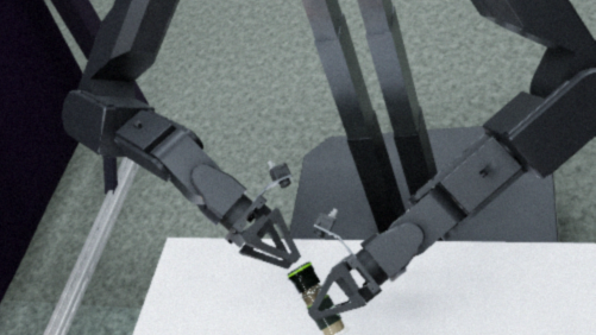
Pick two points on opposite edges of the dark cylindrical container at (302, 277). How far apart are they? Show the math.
True span ≈ 5.0 cm
Edge pixels: (296, 267), (315, 297)
Span in pixels = √((315 − 296)² + (297 − 267)²) = 36 px
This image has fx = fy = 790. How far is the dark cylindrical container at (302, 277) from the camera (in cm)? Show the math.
Distance from the camera = focal length × true span ÷ span in pixels = 790 × 5.0 ÷ 36 = 109.7 cm
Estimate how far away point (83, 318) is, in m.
2.282
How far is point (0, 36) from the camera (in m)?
2.317
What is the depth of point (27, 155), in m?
2.427
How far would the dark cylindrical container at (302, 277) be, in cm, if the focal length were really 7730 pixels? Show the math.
Distance from the camera = focal length × true span ÷ span in pixels = 7730 × 5.0 ÷ 36 = 1073.6 cm
